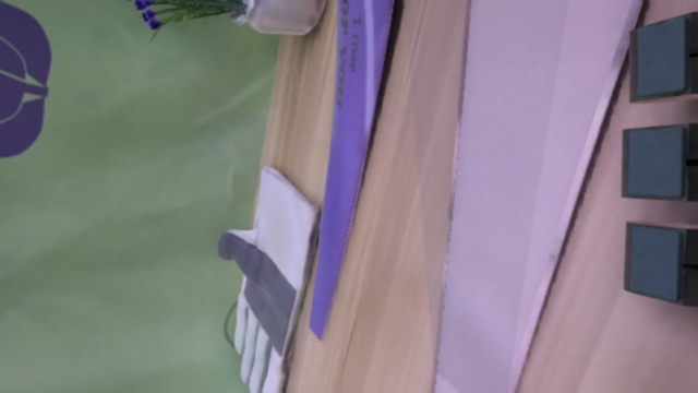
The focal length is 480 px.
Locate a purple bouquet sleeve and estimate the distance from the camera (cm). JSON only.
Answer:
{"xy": [362, 90], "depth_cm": 34.9}

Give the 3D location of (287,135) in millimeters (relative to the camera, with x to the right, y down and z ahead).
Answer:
(-64, -63, 493)

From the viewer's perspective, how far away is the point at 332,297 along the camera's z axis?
40.7 cm

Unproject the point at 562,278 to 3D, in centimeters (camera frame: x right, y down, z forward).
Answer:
(10.0, 3.9, 22.4)

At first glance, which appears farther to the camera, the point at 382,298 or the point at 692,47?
the point at 382,298

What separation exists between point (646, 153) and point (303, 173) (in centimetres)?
33.4

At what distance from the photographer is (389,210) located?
34.0 centimetres

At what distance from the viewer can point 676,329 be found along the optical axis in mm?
182

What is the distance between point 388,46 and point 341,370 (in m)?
0.26

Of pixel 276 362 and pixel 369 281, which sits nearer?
pixel 369 281

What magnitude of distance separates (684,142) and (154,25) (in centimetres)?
36.9

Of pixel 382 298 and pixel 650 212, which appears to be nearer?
pixel 650 212

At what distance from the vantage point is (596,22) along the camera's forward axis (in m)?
0.21

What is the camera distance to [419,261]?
0.31 m

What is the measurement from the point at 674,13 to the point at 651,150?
67 millimetres

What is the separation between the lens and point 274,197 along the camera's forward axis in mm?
490

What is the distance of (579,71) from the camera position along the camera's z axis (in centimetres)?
21.3

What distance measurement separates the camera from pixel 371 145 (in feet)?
1.18
